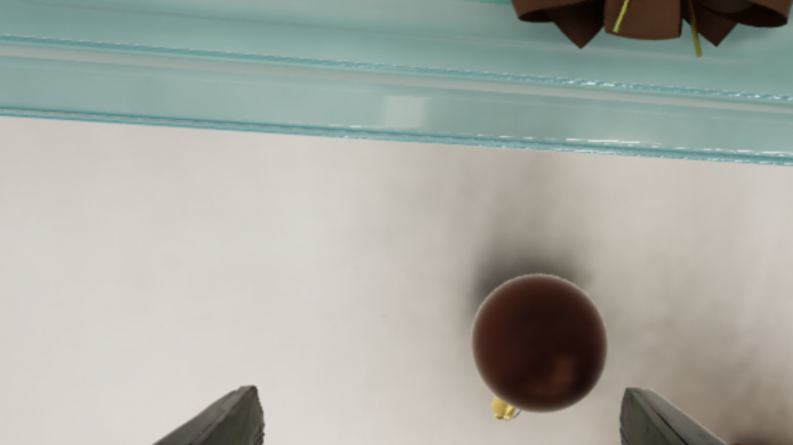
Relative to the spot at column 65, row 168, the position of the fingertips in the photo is lower.
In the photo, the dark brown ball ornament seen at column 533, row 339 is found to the right of the gripper.
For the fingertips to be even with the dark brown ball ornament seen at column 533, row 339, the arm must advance 6.4 centimeters.
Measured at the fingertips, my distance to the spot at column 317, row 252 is 13.7 centimeters.
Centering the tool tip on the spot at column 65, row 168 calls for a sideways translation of 12.9 centimeters to the left.
